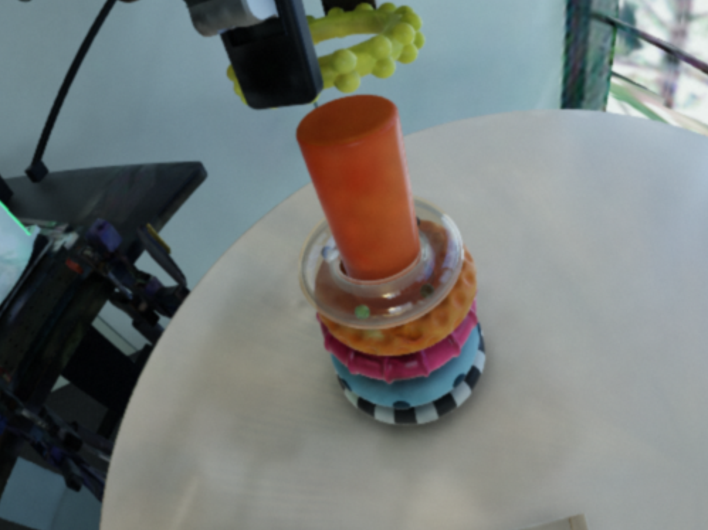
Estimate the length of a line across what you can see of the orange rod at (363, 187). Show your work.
True span: about 3.7 cm
Edges: (317, 195), (409, 180)
Span in pixels = sqrt((409 - 317)^2 + (195 - 180)^2) = 93 px
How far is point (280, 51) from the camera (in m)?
0.084
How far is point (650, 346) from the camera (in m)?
0.273
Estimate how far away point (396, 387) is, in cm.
22.8
